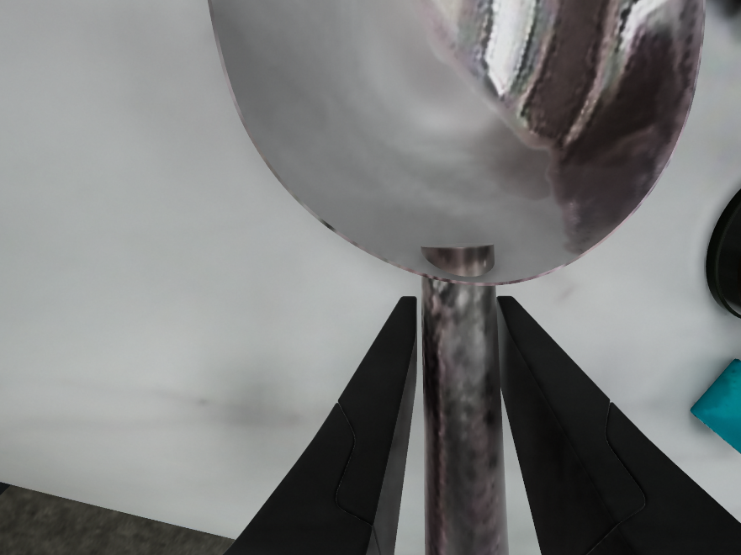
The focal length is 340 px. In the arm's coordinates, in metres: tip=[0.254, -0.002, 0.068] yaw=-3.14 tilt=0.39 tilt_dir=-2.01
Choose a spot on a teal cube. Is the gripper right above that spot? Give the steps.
Teal cube: at (738, 415)
Going straight down, the gripper lands at: (417, 254)
Offset right in the image ≈ 0.163 m
Offset up in the image ≈ -0.089 m
Image right, in the arm's axes = (cos(yaw), sin(yaw)) = (cos(-3.14), sin(-3.14)) = (-1.000, -0.002)
Image up, in the arm's axes = (-sin(yaw), cos(yaw)) = (0.002, -1.000)
Move = offset right · image right + offset up · image up = 0.163 · (-1.000, -0.002) + (-0.089) · (0.002, -1.000) = (-0.163, 0.089) m
Goal = tip + move = (0.254, -0.002) + (-0.163, 0.089) = (0.091, 0.087) m
Length of the move = √((-0.163)² + 0.089²) = 0.186 m
Lined up (within 0.02 m)? 0.186 ≥ 0.02, so no
